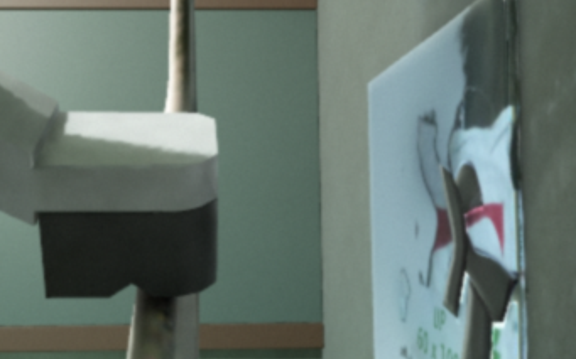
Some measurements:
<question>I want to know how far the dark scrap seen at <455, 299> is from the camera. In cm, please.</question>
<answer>Roughly 123.5 cm</answer>
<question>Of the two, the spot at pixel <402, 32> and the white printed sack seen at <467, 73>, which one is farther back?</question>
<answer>The spot at pixel <402, 32></answer>
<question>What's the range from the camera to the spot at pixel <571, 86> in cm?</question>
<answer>Roughly 88.8 cm</answer>
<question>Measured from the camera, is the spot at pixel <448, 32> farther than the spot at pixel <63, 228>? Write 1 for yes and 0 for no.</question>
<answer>1</answer>
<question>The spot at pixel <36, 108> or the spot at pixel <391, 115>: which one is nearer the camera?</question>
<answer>The spot at pixel <36, 108></answer>
